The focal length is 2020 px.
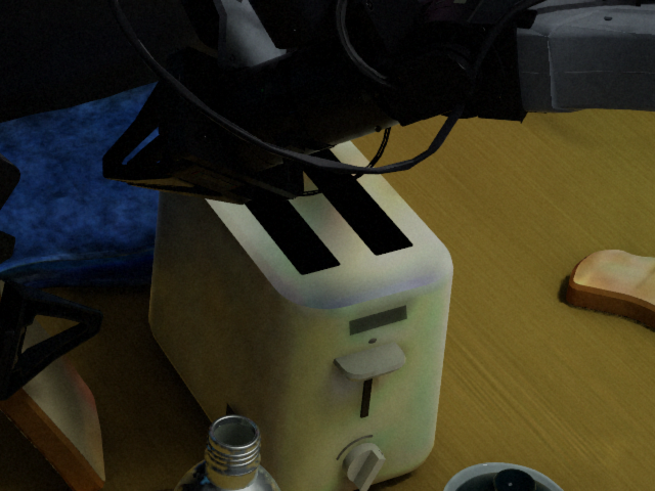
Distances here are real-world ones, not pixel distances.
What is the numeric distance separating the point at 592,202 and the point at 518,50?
2.015ft

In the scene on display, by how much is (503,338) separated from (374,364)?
0.258 metres

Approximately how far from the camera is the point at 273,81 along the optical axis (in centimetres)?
110.1

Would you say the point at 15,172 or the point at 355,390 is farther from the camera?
the point at 355,390

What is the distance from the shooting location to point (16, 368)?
1150 millimetres

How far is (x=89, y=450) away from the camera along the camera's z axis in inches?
50.97

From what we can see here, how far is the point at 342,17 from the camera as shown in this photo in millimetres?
1045

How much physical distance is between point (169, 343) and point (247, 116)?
31.9cm

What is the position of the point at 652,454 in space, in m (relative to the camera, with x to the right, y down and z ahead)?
(0.222, 0.143, 1.382)

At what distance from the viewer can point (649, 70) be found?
1.003m

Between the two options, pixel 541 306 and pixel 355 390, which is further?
pixel 541 306

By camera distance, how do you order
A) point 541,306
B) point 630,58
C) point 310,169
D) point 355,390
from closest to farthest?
point 630,58, point 355,390, point 310,169, point 541,306

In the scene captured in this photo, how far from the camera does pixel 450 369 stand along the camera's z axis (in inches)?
56.50

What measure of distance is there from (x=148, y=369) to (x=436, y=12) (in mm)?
464

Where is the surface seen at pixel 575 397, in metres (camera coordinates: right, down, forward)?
(0.175, 0.107, 1.423)

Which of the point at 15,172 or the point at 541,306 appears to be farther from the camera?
the point at 541,306

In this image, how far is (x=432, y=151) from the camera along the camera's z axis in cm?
103.0

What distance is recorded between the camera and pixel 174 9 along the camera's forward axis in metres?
1.639

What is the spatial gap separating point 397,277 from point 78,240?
33.1 centimetres

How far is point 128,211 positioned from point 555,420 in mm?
357

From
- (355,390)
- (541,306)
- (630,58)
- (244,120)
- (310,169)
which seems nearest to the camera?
(630,58)

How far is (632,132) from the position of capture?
170.2 cm

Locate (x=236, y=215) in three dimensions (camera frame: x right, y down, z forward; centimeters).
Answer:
(-5.7, -1.9, 127.5)
